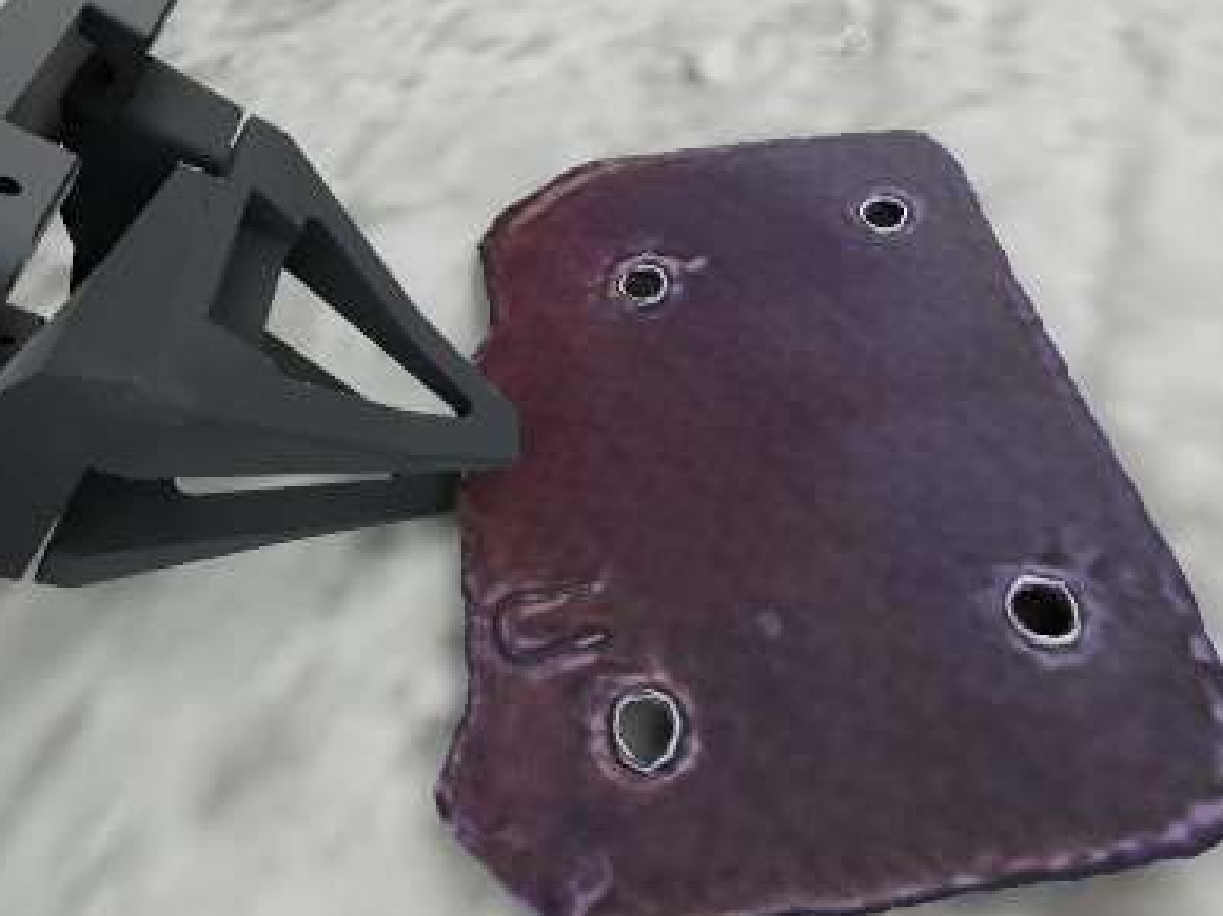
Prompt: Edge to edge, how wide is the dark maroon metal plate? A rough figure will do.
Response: ~15 centimetres

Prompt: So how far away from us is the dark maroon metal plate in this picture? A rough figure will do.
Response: ~14 centimetres

